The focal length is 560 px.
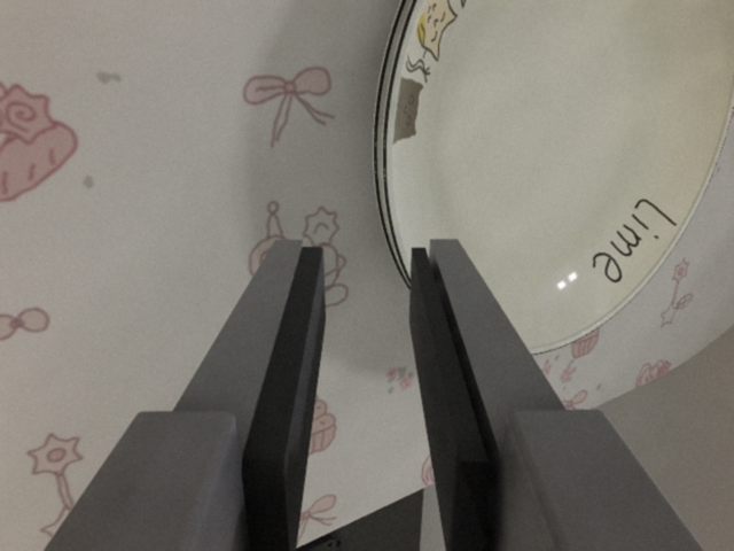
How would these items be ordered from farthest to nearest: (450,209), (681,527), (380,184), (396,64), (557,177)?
1. (557,177)
2. (450,209)
3. (380,184)
4. (396,64)
5. (681,527)

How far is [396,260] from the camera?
205mm

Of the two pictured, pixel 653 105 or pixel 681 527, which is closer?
pixel 681 527

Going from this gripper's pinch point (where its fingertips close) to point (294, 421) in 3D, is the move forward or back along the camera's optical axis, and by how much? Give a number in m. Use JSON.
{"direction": "back", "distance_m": 0.037}

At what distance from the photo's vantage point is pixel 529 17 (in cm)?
22.3

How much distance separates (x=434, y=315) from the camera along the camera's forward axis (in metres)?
0.061

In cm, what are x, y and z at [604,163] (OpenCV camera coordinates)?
(11.8, -5.5, 27.8)

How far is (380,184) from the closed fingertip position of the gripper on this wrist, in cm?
11.1

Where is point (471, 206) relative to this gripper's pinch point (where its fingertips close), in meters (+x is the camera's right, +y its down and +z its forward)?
(0.045, -0.031, 0.157)

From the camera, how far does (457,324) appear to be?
0.058m

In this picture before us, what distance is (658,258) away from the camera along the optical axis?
28.8 cm

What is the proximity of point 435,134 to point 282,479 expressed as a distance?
0.627 feet

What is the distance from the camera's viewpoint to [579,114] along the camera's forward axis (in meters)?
0.258

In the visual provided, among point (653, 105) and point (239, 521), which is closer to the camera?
point (239, 521)

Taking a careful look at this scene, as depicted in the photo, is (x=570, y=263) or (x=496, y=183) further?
(x=570, y=263)

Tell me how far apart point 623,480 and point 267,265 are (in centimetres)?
5.1

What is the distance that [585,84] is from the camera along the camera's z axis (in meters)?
0.253

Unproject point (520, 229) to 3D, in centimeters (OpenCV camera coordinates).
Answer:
(7.1, -2.2, 26.2)

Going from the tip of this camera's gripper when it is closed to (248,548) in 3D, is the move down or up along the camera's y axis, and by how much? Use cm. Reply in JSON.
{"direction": "down", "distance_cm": 1.9}

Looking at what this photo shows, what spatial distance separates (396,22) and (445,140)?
0.191 ft

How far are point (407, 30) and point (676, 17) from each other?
0.162 metres

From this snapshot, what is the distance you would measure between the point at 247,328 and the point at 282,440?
0.057ft

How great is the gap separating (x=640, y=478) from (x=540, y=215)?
0.247 meters

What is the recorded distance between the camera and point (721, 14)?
0.833 ft

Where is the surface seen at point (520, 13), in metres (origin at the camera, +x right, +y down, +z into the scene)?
(0.060, -0.103, 0.220)

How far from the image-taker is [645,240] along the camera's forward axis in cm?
28.9

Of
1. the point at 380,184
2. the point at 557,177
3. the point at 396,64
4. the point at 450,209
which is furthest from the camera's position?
the point at 557,177
